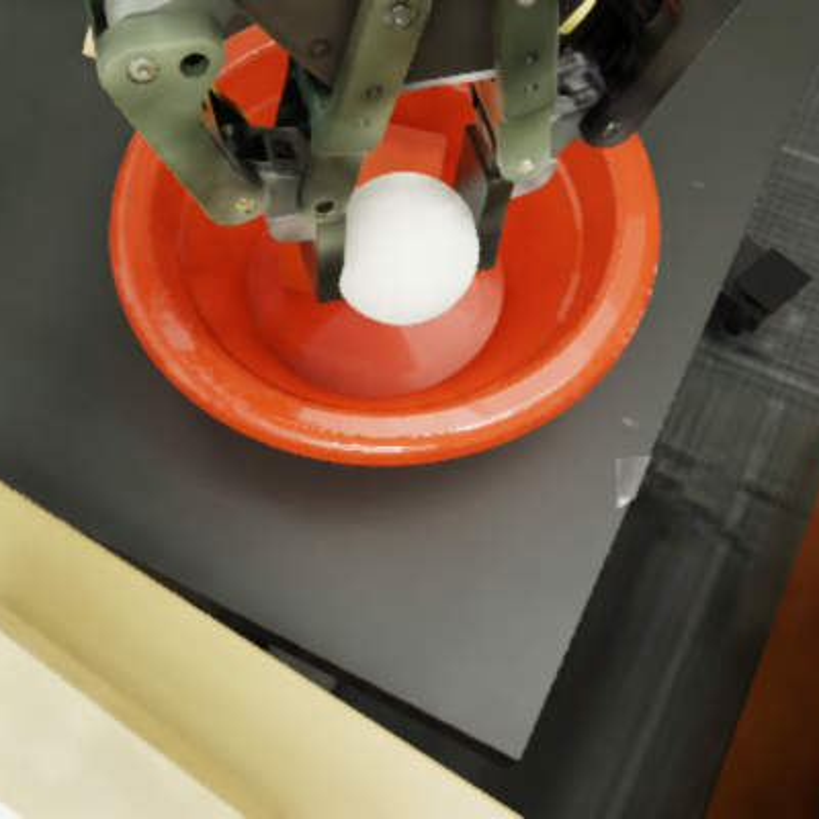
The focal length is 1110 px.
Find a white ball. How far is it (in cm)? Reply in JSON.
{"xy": [390, 246], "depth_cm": 27.2}
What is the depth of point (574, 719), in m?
1.043
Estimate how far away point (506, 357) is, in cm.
36.0
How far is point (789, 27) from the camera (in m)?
0.436
